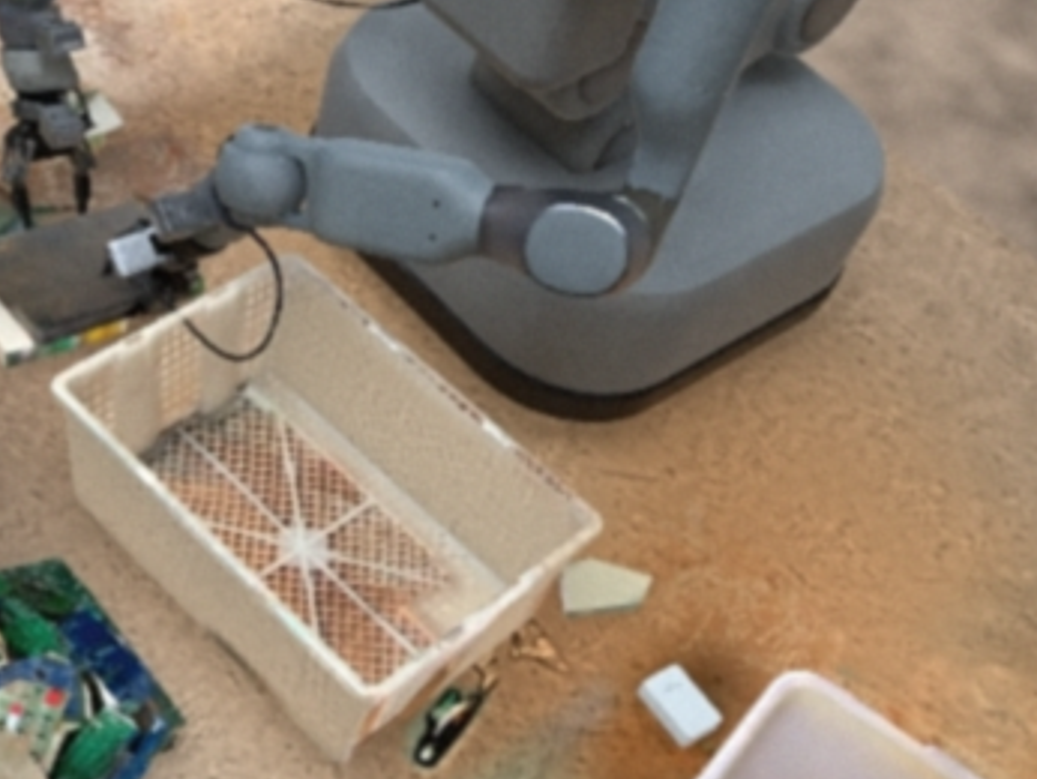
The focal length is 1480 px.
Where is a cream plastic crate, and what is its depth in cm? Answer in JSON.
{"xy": [277, 501], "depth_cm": 164.7}
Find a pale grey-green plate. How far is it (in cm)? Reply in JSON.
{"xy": [579, 585], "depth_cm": 164.9}
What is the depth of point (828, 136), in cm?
178.7
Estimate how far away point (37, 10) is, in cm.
166.6
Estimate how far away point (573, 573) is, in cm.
165.7
